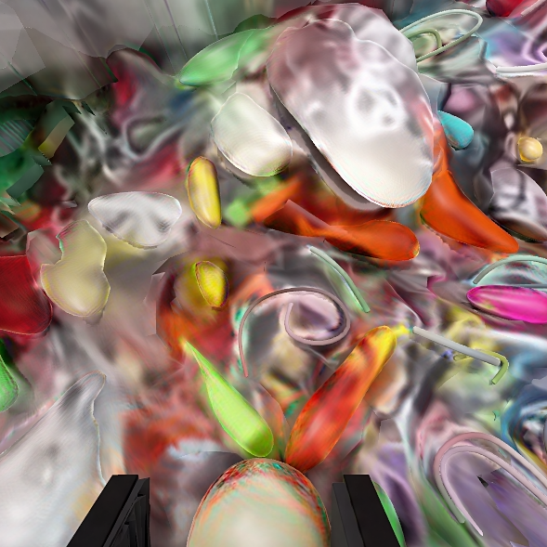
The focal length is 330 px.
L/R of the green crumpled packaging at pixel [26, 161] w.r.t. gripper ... Left
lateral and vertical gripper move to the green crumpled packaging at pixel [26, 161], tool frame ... Left 5.7 inches; up 4.5 inches
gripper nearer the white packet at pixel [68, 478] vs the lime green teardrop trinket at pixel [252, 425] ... The lime green teardrop trinket
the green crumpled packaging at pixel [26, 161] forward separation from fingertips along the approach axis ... 5.4 inches
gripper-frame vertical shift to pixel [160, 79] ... Up 5.6 inches
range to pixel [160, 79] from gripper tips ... 6.9 inches
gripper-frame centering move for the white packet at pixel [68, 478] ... Left 3.1 inches; down 1.4 inches
